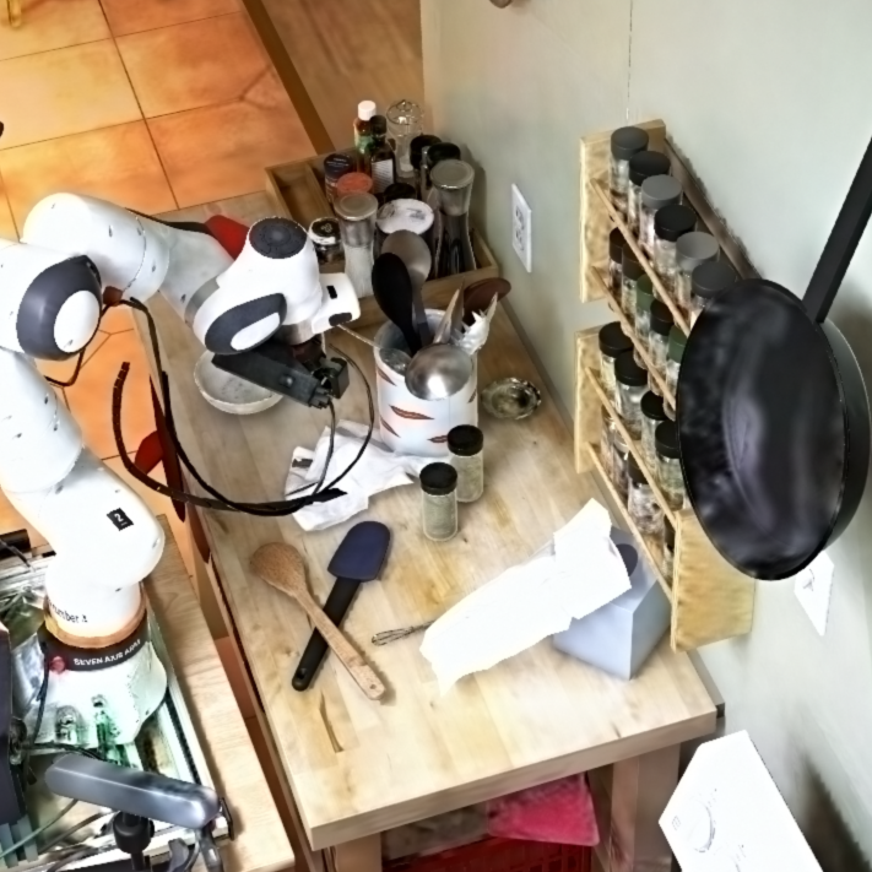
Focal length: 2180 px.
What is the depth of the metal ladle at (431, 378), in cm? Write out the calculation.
True span ≈ 8.9 cm
Endpoints: (414, 396), (461, 348)
Apparent span = √((461 - 414)² + (396 - 348)²) = 67 px
Depth = focal length × true span / apparent span = 2180 × 8.9 / 67 = 289.6 cm
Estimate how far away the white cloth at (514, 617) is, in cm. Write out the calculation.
True span ≈ 27.7 cm
Endpoints: (437, 678), (612, 542)
Apparent span = √((612 - 437)² + (678 - 542)²) = 222 px
Depth = focal length × true span / apparent span = 2180 × 27.7 / 222 = 272.0 cm
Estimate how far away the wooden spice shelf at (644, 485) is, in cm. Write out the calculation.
True span ≈ 38.3 cm
Endpoints: (574, 354), (726, 638)
Apparent span = √((726 - 574)² + (638 - 354)²) = 322 px
Depth = focal length × true span / apparent span = 2180 × 38.3 / 322 = 259.3 cm
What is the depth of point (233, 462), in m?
3.050
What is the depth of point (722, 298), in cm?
204.6
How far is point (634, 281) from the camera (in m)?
2.431
